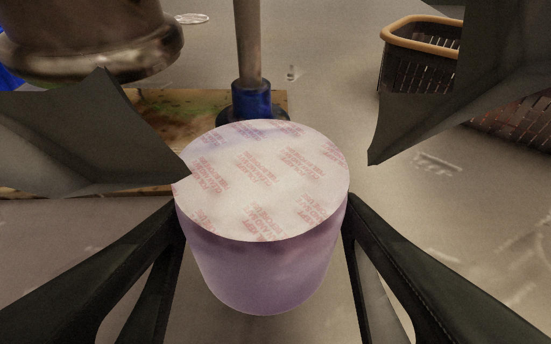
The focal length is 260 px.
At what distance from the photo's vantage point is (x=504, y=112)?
26.9cm

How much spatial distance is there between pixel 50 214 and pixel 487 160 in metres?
0.392

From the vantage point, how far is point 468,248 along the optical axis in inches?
7.41

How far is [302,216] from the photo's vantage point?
75 mm

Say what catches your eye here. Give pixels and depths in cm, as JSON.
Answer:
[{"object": "foil disc", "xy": [190, 17], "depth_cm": 59.0}, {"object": "sealed jar", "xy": [243, 249], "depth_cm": 7.2}]

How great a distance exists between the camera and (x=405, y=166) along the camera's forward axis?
0.820 ft

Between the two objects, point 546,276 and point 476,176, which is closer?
point 546,276

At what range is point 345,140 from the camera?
0.279m

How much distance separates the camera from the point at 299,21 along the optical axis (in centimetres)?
61.0

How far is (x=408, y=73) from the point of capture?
0.306 metres

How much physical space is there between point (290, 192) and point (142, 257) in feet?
0.155

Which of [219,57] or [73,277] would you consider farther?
[219,57]

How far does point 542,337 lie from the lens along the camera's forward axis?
0.149 feet

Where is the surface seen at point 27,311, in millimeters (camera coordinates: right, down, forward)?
(-49, 27, 51)

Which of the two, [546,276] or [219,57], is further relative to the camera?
[219,57]

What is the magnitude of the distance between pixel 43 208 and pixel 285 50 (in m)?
0.419

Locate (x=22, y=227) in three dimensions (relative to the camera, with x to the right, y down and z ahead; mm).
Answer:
(-189, 41, 194)

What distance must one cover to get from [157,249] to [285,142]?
0.058m
